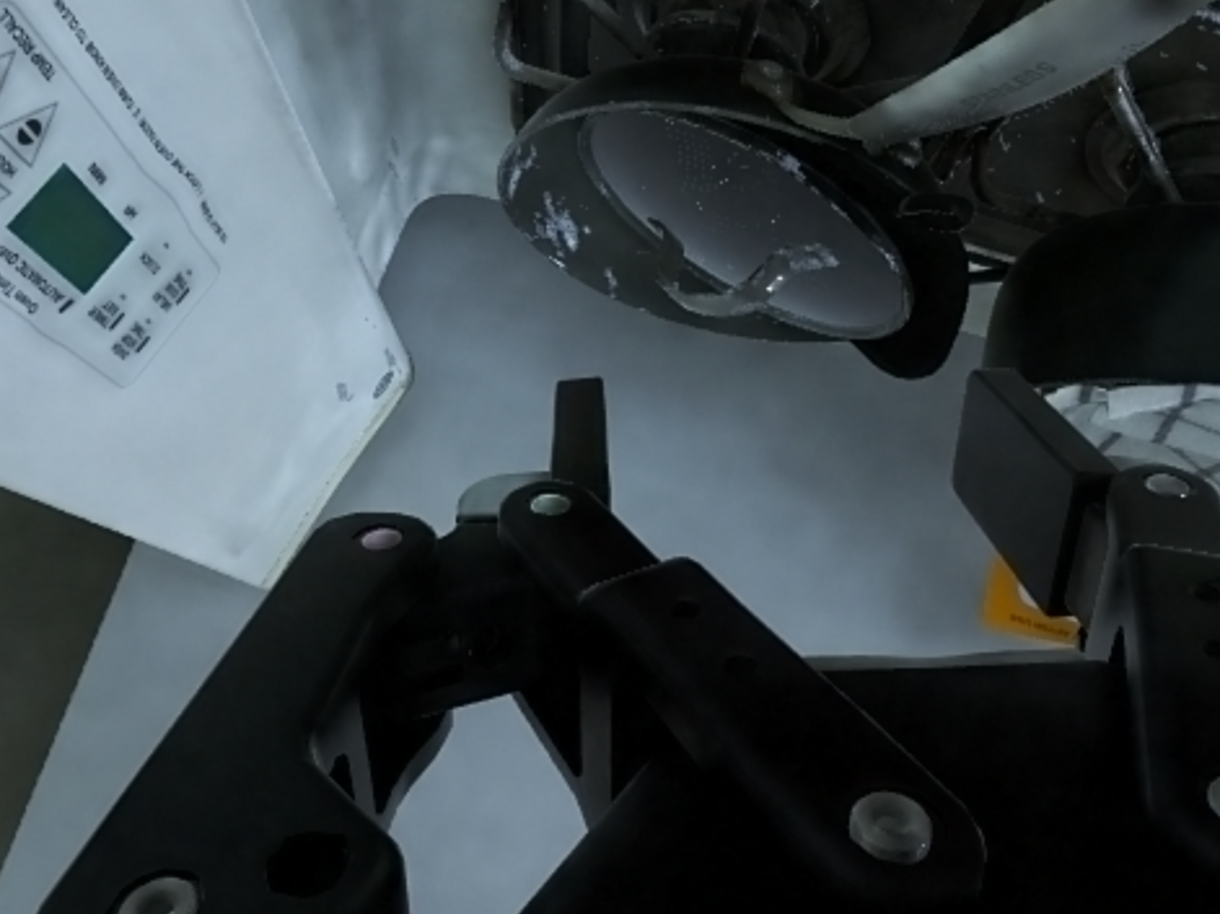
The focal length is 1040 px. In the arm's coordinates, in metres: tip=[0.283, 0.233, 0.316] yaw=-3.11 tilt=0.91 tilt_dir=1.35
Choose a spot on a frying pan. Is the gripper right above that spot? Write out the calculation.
Frying pan: pixel (1037, 58)
Spot straight below the gripper: above the picture
Error right in the picture ≈ 0.048 m
Error up in the picture ≈ -0.059 m
Picture right, in the arm's axes = (cos(yaw), sin(yaw)) = (cos(-3.11), sin(-3.11)) = (-1.000, -0.032)
Picture up, in the arm's axes = (-sin(yaw), cos(yaw)) = (0.032, -1.000)
Move = error right × picture right + error up × picture up = 0.048 × (-1.000, -0.032) + (-0.059) × (0.032, -1.000) = (-0.050, 0.057) m
Goal = tip + move = (0.283, 0.233) + (-0.050, 0.057) = (0.233, 0.290) m
Length of the move = √((-0.050)² + 0.057²) = 0.076 m
Lined up (within 0.02 m)? 0.076 ≥ 0.02, so no
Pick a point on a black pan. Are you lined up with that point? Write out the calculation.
Black pan: pixel (1130, 317)
Spot straight below the gripper: above the picture
Error right in the picture ≈ 0.146 m
Error up in the picture ≈ -0.202 m
Picture right, in the arm's axes = (cos(yaw), sin(yaw)) = (cos(-3.11), sin(-3.11)) = (-1.000, -0.032)
Picture up, in the arm's axes = (-sin(yaw), cos(yaw)) = (0.032, -1.000)
Move = error right × picture right + error up × picture up = 0.146 × (-1.000, -0.032) + (-0.202) × (0.032, -1.000) = (-0.152, 0.197) m
Goal = tip + move = (0.283, 0.233) + (-0.152, 0.197) = (0.131, 0.430) m
Length of the move = √((-0.152)² + 0.197²) = 0.249 m
Lined up (within 0.02 m)? 0.249 ≥ 0.02, so no
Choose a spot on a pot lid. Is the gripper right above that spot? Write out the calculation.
Pot lid: pixel (692, 185)
Spot straight below the gripper: above the picture
Error right in the picture ≈ -0.029 m
Error up in the picture ≈ -0.231 m
Picture right, in the arm's axes = (cos(yaw), sin(yaw)) = (cos(-3.11), sin(-3.11)) = (-1.000, -0.032)
Picture up, in the arm's axes = (-sin(yaw), cos(yaw)) = (0.032, -1.000)
Move = error right × picture right + error up × picture up = -0.029 × (-1.000, -0.032) + (-0.231) × (0.032, -1.000) = (0.022, 0.232) m
Goal = tip + move = (0.283, 0.233) + (0.022, 0.232) = (0.305, 0.465) m
Length of the move = √(0.022² + 0.232²) = 0.233 m
Lined up (within 0.02 m)? 0.233 ≥ 0.02, so no
